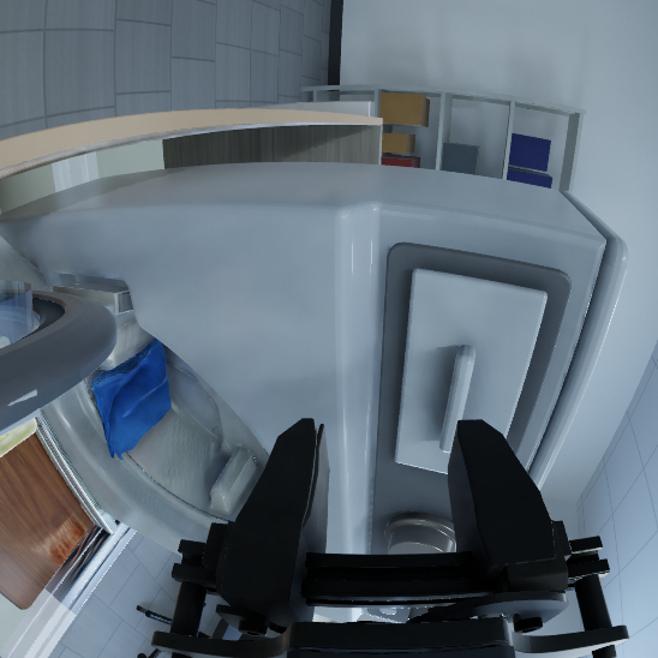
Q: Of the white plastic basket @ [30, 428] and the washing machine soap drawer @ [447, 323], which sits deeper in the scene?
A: the white plastic basket
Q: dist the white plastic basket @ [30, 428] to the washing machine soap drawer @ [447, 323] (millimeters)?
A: 389 millimeters
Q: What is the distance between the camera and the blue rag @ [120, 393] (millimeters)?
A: 365 millimeters
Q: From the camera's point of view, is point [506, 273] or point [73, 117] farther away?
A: point [73, 117]
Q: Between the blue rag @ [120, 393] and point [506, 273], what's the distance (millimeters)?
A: 371 millimeters
